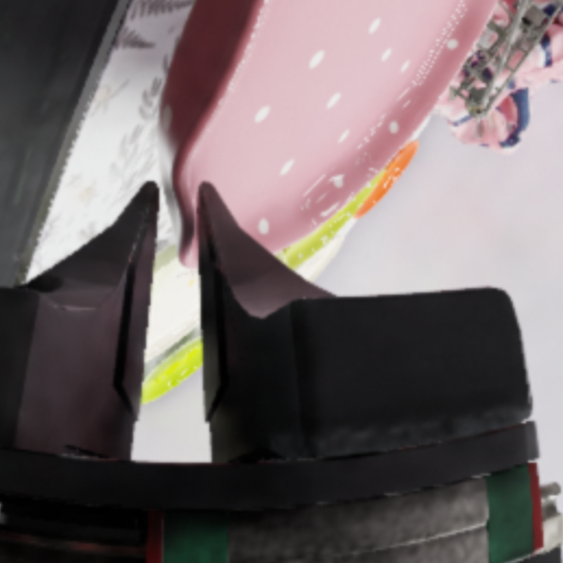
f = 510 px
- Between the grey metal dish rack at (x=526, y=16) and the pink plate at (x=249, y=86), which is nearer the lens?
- the pink plate
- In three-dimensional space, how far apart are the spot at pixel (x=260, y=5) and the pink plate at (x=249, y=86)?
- approx. 50 mm
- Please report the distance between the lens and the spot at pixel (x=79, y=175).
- approx. 223 mm
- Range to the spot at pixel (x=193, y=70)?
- approx. 100 mm
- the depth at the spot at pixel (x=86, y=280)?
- approx. 78 mm
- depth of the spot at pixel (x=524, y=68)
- approx. 510 mm
